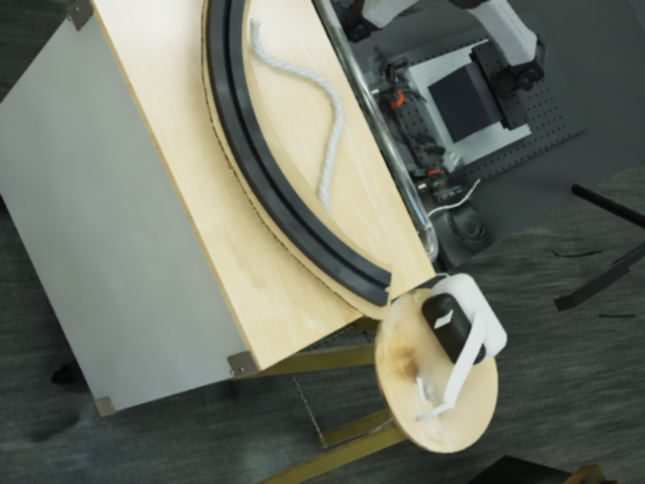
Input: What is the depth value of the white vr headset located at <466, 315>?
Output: About 1.88 m
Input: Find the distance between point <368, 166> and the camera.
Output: About 1.83 m
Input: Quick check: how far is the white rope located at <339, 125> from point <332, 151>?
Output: About 0.06 m
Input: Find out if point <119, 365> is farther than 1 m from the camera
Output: Yes
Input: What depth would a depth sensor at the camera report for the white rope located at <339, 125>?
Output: About 1.79 m
